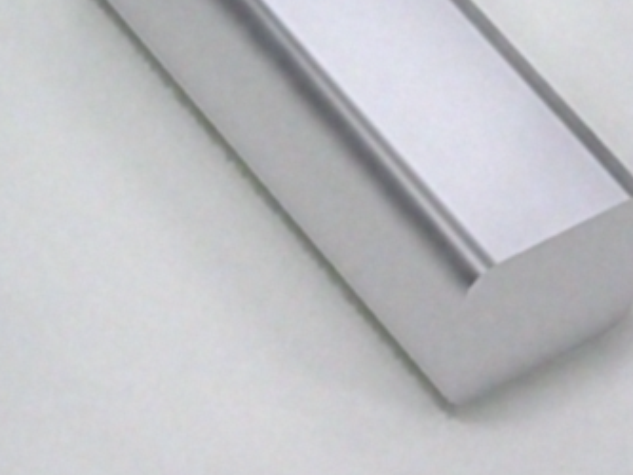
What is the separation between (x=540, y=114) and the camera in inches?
15.74

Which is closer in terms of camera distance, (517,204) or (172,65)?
(517,204)

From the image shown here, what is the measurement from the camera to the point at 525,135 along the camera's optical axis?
15.66 inches

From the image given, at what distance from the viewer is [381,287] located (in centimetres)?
40.2

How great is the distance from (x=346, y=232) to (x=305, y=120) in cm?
1.2

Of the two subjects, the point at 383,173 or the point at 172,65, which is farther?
the point at 172,65

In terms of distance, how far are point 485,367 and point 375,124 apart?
0.027 metres

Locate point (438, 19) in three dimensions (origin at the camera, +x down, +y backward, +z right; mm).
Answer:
(-22, -407, 12)

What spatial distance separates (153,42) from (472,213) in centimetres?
5.1

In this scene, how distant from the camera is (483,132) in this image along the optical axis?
398 millimetres

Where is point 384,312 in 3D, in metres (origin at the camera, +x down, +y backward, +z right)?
(0.008, -0.404, 0.007)

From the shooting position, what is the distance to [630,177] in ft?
1.300

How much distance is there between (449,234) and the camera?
389 mm

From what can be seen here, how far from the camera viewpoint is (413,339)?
1.315 feet

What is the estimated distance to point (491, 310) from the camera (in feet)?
1.288

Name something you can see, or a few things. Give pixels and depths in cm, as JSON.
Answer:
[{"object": "silver rectangular block", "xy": [345, 101], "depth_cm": 39.9}]
